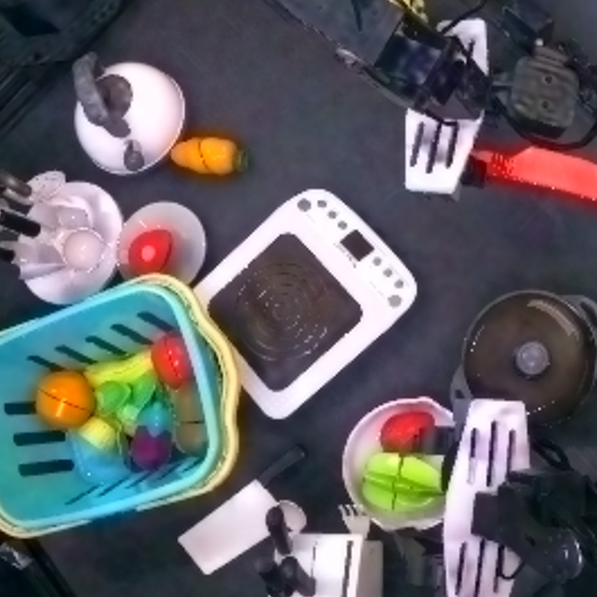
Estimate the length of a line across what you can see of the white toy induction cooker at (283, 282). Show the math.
Real size ~ 15.2 cm
Edge pixels: (245, 240), (353, 359)
Apparent size = sqrt((353 - 245)**2 + (359 - 240)**2) = 161 px
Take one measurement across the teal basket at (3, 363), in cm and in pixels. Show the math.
Real size ~ 18.3 cm
Edge pixels: (64, 308), (131, 509)
Apparent size = sqrt((131 - 64)**2 + (509 - 308)**2) = 212 px
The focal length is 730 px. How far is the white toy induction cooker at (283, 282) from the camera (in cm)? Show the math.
Distance = focal length * real size / apparent size = 730 * 15.2 / 161 = 68.9 cm
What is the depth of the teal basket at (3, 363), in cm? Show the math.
Distance = focal length * real size / apparent size = 730 * 18.3 / 212 = 63.0 cm
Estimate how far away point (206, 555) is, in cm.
68.3
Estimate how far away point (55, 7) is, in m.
0.773
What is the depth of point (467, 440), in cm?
44.9
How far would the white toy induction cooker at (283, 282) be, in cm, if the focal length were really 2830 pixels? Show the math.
Distance = focal length * real size / apparent size = 2830 * 15.2 / 161 = 267.2 cm
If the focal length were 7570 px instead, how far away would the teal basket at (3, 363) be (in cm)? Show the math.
Distance = focal length * real size / apparent size = 7570 * 18.3 / 212 = 653.4 cm
